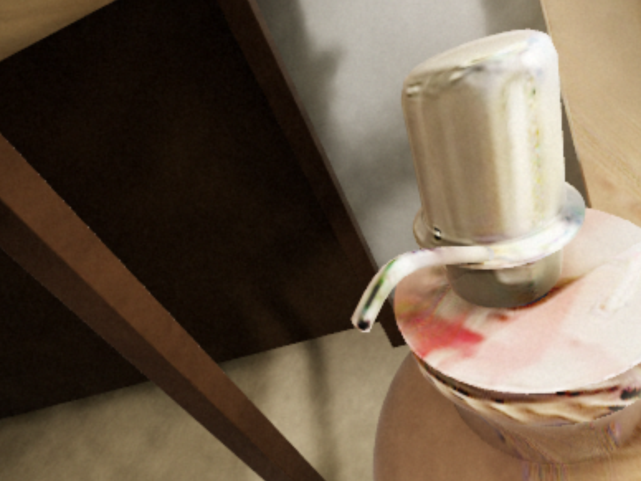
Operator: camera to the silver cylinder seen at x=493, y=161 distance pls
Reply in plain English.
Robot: About 138 millimeters.
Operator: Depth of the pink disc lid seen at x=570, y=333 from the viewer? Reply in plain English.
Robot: It's 152 millimeters away.
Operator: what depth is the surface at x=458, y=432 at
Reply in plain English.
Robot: Looks like 227 millimeters.
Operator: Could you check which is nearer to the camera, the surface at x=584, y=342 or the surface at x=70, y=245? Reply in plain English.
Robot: The surface at x=584, y=342 sits closer.
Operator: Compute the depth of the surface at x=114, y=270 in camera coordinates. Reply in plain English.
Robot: About 371 millimeters from the camera.
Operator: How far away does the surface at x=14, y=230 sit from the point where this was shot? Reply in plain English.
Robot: The camera is 322 millimeters from the surface at x=14, y=230.
